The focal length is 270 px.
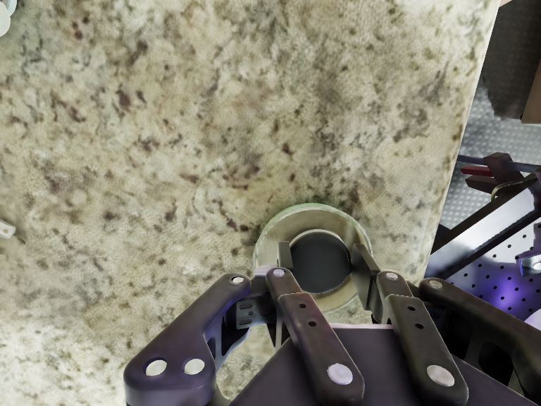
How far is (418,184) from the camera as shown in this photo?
0.173 m

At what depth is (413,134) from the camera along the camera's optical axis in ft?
0.542

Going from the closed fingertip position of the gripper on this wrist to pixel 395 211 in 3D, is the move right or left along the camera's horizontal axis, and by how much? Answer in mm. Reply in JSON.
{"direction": "right", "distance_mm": 52}

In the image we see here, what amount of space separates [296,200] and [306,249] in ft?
0.106

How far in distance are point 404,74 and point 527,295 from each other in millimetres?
500

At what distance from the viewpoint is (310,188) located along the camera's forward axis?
17.3cm

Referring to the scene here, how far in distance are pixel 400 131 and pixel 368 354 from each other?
5.13 inches

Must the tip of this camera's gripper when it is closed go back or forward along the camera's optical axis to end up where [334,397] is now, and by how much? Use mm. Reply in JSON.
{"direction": "back", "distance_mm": 108}

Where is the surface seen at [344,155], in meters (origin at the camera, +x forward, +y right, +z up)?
(0.168, 0.045, 0.029)

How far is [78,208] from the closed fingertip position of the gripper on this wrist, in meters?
0.154

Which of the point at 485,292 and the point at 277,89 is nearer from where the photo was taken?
the point at 277,89

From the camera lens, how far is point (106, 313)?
0.634 feet

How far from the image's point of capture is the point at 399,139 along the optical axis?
166mm

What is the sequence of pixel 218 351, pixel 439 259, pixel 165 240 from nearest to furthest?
pixel 218 351, pixel 165 240, pixel 439 259

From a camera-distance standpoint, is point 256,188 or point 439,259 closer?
point 256,188

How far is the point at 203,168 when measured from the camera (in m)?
0.168

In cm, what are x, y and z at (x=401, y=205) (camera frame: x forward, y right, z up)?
(17.6, 8.5, -0.2)

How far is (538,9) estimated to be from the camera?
39.46 inches

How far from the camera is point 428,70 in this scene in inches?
6.15

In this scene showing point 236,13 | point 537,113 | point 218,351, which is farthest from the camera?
point 537,113

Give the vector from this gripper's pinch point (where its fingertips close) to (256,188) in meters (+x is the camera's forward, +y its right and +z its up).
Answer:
(0.002, -0.038, 0.042)

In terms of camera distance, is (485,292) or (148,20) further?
(485,292)

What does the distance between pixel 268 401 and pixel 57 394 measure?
0.786 feet

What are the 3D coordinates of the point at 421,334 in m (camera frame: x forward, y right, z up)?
(0.082, 0.045, -0.039)

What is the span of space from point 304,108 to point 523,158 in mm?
1431

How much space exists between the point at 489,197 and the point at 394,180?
1331 mm

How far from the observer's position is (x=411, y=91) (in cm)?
15.9
